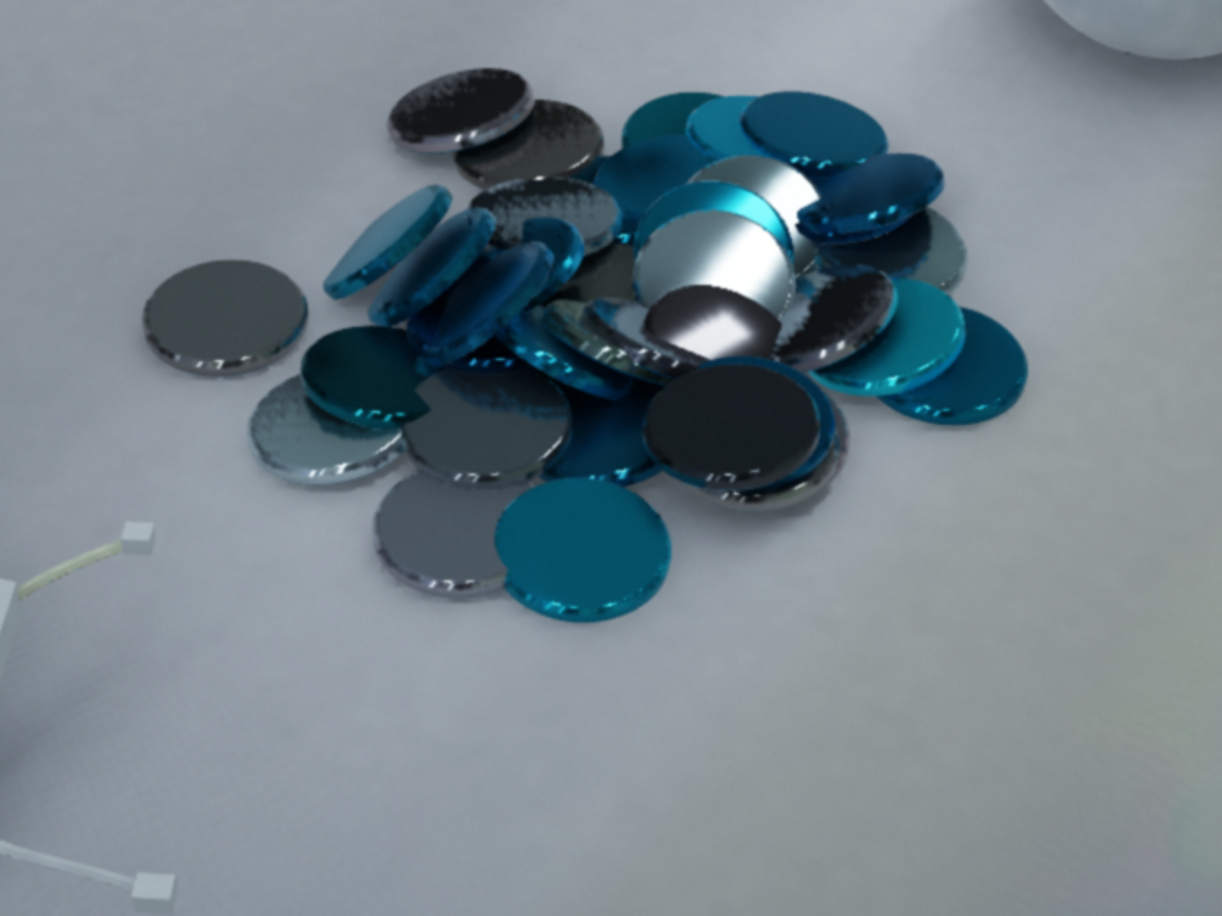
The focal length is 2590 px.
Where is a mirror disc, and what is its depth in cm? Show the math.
Location: (581, 555)
Opposite edges: (496, 549), (671, 549)
Apparent size = 671 − 496 = 175 px
Physical size ≈ 2.6 cm
Distance from the camera = focal length × physical size ÷ apparent size = 2590 × 2.6 ÷ 175 = 38.5 cm
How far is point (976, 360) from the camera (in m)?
0.425
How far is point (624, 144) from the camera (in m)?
0.469
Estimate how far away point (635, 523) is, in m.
0.396
